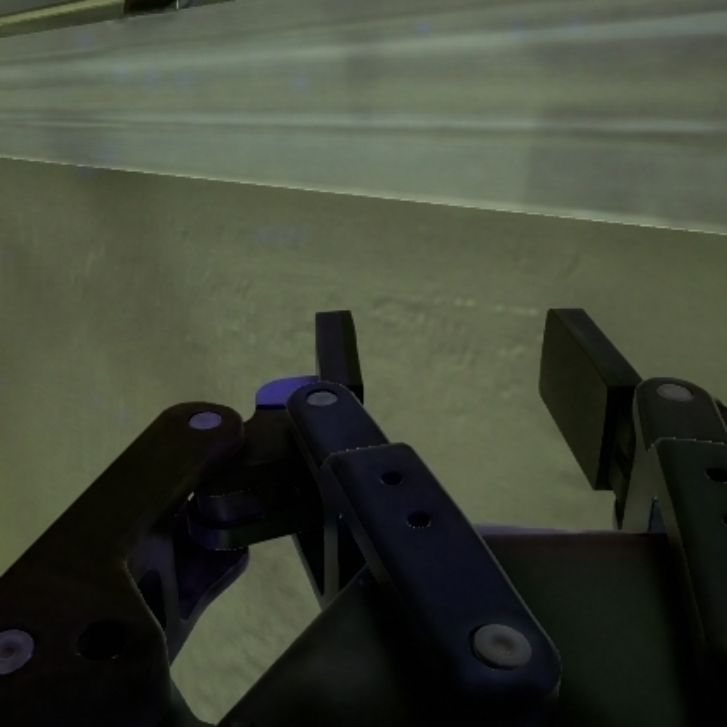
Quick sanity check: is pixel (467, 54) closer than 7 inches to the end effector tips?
yes
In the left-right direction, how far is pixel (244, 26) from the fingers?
2.1 inches left
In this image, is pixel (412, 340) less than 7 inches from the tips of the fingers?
yes
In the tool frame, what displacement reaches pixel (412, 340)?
0.2 inches right / 1.5 inches down / 3.5 inches forward
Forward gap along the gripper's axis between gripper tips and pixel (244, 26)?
about 5.5 inches
